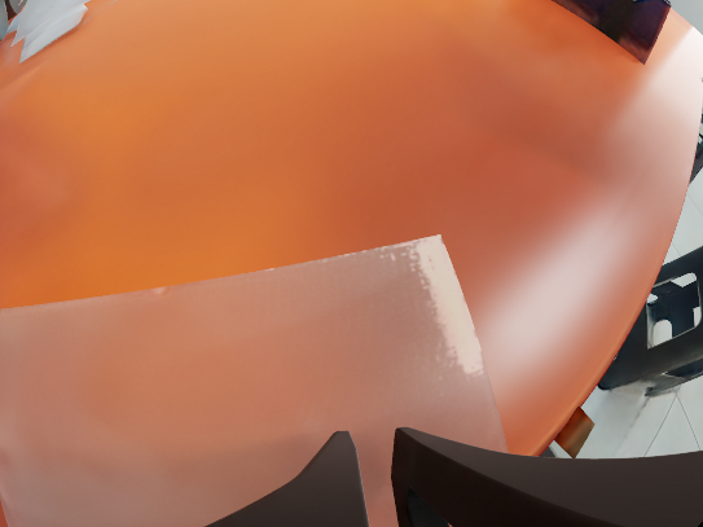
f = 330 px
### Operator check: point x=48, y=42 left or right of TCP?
left

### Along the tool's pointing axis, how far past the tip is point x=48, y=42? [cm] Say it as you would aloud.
ten centimetres

